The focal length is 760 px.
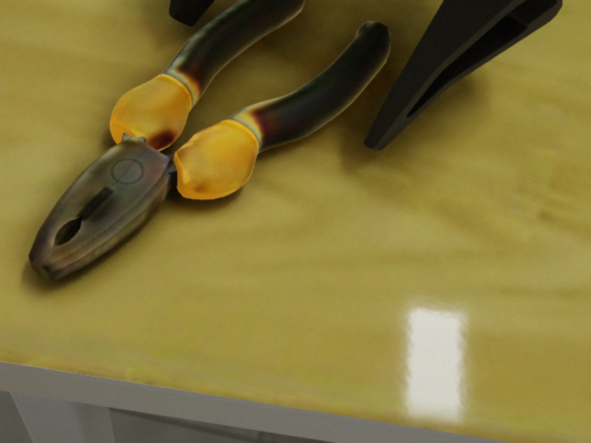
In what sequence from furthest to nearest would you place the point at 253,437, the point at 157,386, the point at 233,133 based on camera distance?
1. the point at 253,437
2. the point at 233,133
3. the point at 157,386

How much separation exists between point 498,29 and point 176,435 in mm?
789

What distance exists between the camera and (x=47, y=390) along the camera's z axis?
0.698 feet

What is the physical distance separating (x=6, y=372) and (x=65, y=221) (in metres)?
0.044

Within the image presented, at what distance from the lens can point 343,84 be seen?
25.1 cm

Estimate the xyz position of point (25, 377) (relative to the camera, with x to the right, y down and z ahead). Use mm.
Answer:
(-74, 42, 206)

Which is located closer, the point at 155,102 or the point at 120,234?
the point at 120,234

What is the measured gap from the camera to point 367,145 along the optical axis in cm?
24.0

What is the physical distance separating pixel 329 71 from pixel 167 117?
0.187 feet

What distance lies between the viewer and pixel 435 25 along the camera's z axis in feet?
0.708

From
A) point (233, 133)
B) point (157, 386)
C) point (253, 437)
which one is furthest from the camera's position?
point (253, 437)

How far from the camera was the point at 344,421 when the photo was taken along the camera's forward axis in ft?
0.679

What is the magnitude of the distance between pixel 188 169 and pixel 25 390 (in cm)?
7.9

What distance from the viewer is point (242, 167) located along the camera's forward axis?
0.229 m

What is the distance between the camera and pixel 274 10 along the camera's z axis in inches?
10.67

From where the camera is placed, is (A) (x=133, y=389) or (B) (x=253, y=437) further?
(B) (x=253, y=437)

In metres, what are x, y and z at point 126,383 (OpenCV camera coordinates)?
(-0.045, 0.043, 0.202)

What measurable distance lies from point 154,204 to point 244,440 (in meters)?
0.772

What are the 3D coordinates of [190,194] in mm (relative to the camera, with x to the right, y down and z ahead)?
(-32, -8, 228)

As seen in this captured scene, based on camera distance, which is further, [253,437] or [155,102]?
[253,437]

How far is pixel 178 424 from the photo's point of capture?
94.2cm

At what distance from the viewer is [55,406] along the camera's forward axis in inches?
14.98

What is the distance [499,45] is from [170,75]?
0.353 feet
